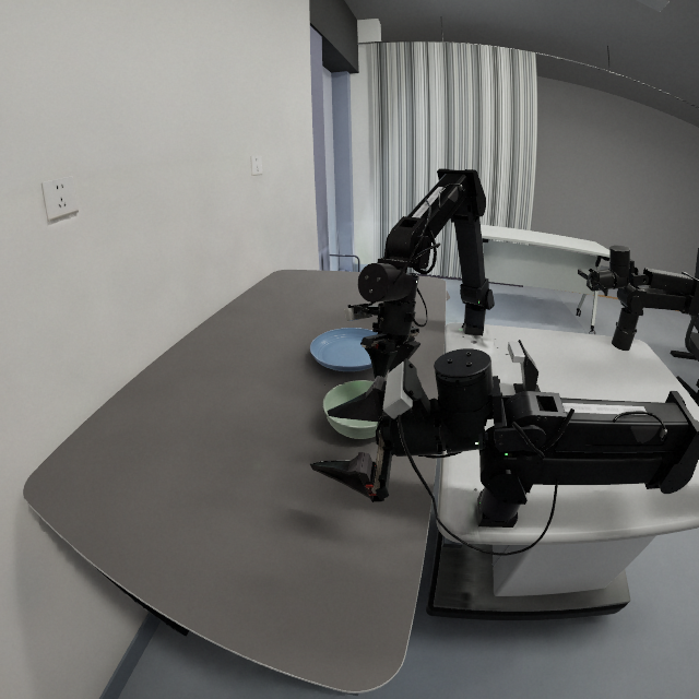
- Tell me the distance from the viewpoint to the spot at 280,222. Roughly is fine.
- Its depth is about 154 cm.
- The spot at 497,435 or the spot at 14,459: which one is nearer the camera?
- The spot at 497,435.
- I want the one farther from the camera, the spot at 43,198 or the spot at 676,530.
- The spot at 43,198 is further away.
